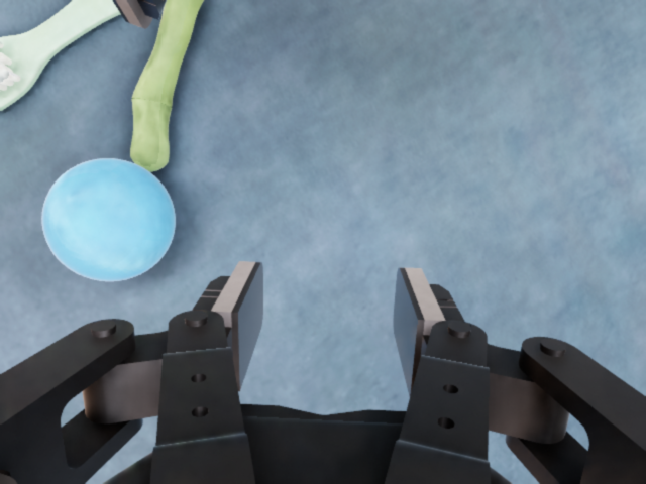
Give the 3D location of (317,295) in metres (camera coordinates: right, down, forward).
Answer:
(-0.003, 0.031, 0.292)

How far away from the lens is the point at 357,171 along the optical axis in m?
0.287

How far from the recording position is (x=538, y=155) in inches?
11.24

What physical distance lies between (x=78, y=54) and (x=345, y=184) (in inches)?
6.55

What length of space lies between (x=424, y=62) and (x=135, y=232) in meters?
0.179

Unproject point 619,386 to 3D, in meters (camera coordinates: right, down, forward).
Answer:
(0.055, 0.027, 0.094)

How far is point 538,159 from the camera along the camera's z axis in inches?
11.25

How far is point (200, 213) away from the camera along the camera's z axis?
0.290 metres

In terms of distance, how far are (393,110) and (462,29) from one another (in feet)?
0.191

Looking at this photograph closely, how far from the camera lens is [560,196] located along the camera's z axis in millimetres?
287

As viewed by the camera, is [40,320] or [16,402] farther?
[40,320]

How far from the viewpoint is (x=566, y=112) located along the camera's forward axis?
284mm

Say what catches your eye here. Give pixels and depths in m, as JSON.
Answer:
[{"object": "blue ball", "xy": [117, 207], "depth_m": 0.231}]

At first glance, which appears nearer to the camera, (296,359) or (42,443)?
(42,443)

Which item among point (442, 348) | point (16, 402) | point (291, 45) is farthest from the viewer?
point (291, 45)

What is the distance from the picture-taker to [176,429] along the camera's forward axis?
0.236 feet

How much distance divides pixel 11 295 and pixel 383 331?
0.710 ft

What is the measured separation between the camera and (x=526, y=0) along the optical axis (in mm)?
280
